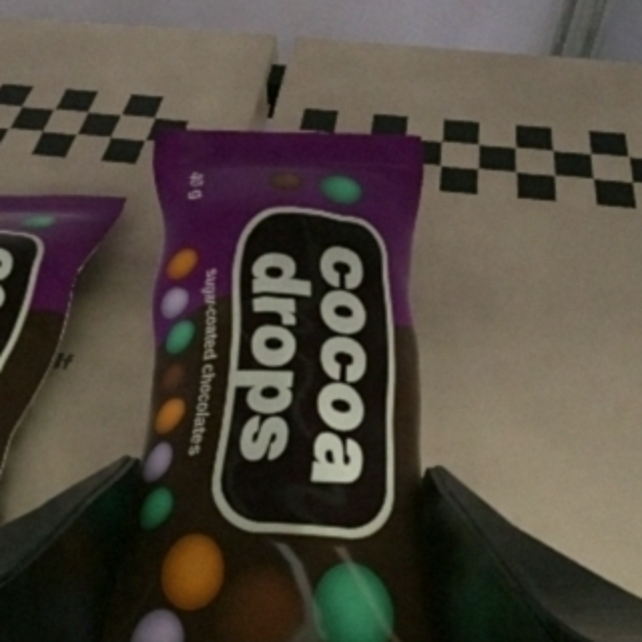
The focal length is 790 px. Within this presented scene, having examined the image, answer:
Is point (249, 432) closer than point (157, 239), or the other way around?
point (249, 432)

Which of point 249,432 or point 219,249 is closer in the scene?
point 249,432

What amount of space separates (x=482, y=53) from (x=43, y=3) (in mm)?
333

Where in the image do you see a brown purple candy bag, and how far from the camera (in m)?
(269,430), 0.140 m

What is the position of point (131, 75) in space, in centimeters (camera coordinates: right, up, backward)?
(-7.1, 9.1, -30.2)

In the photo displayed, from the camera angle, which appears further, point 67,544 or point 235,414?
point 235,414

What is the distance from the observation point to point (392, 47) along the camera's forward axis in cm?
31.5

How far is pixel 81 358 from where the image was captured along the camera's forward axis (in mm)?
213

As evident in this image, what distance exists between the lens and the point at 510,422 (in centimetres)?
20.1

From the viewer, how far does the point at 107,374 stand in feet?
0.689

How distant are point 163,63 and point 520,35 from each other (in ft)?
1.484

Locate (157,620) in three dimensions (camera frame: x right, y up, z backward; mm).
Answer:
(-26, -48, -122)

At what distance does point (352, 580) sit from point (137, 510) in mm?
40

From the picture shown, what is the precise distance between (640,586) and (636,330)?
0.252ft

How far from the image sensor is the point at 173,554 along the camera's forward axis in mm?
126

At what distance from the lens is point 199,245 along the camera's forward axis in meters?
0.171

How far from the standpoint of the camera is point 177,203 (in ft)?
0.594

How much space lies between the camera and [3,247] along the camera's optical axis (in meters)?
0.210
